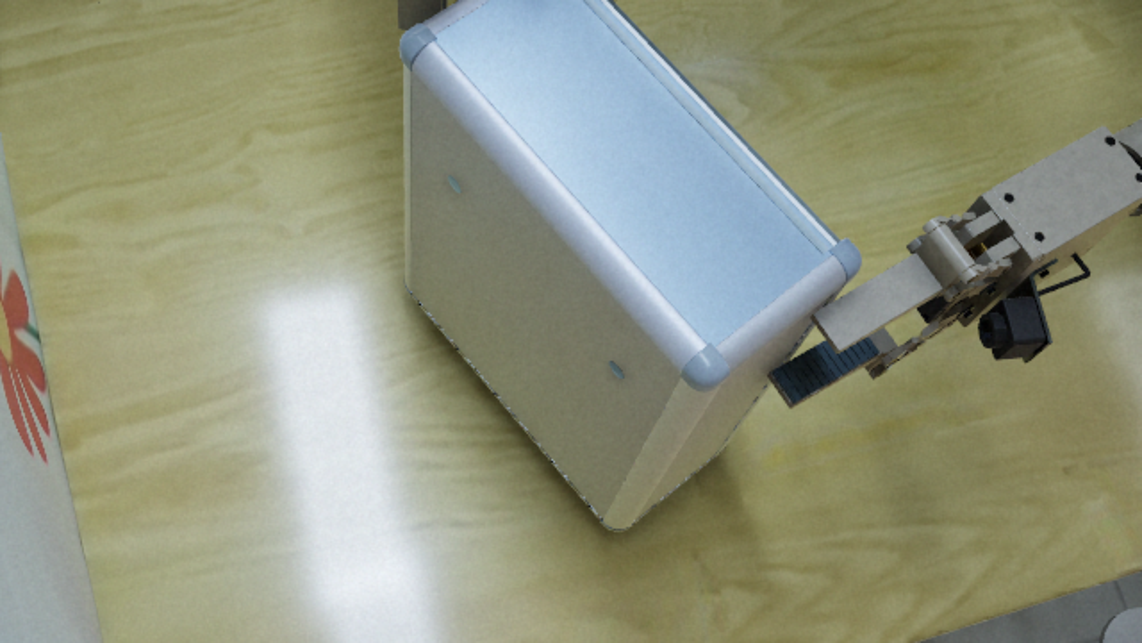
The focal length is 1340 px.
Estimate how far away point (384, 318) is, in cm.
86.1
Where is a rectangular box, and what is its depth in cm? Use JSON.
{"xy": [564, 175], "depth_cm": 58.2}
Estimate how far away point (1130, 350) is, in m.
0.929
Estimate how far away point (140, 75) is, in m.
0.902
